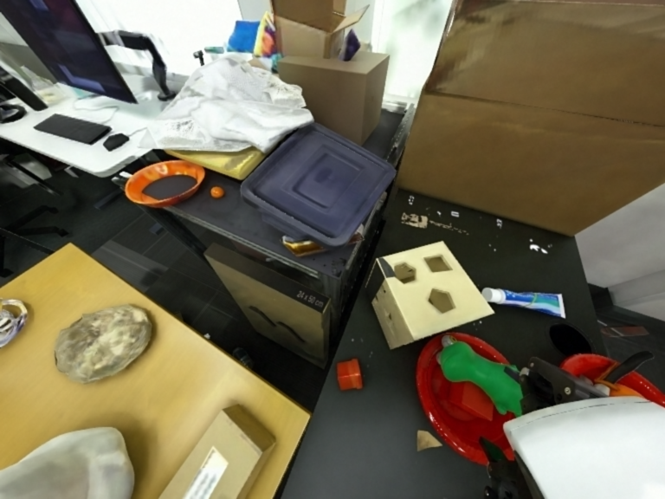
* **the wooden shape sorter box seen at x=435, y=305 width, estimated:** 183 mm
* **nearest pick (the flat cardboard box seen at x=284, y=323, the dark blue plastic lid seen at x=317, y=177):** the dark blue plastic lid
* **which farther the wooden shape sorter box seen at x=435, y=305 vs the small brown cardboard box seen at x=249, y=444:** the wooden shape sorter box
